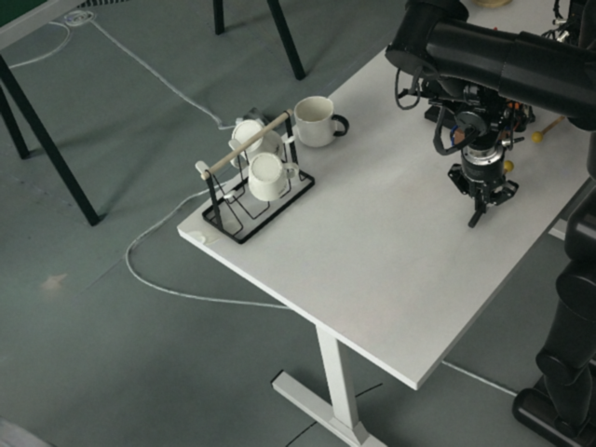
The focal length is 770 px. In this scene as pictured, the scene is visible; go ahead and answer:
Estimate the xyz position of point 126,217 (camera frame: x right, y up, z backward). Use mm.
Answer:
(-598, 21, -2687)

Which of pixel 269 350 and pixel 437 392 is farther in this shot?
pixel 269 350

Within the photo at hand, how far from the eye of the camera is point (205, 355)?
226.8 centimetres

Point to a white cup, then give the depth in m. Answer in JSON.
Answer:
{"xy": [313, 118], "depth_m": 1.732}

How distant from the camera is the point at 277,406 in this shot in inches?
83.73

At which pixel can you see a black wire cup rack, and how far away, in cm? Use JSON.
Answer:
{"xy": [215, 204], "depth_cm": 149.8}

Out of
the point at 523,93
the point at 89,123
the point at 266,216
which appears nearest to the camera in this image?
the point at 523,93

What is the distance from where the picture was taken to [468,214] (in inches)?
59.31

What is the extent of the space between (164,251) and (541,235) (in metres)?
1.426

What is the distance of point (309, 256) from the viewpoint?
1.492 metres

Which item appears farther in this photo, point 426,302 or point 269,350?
point 269,350

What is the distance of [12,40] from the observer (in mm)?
2262

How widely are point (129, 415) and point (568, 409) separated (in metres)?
1.170

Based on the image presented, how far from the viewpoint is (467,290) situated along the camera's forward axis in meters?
1.391

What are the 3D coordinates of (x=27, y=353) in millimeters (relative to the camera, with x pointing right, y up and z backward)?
(-828, -398, -2361)

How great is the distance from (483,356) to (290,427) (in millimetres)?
571

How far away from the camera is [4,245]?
2678 millimetres

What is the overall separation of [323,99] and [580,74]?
779 mm

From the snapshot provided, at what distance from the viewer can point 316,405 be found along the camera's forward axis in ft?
6.734
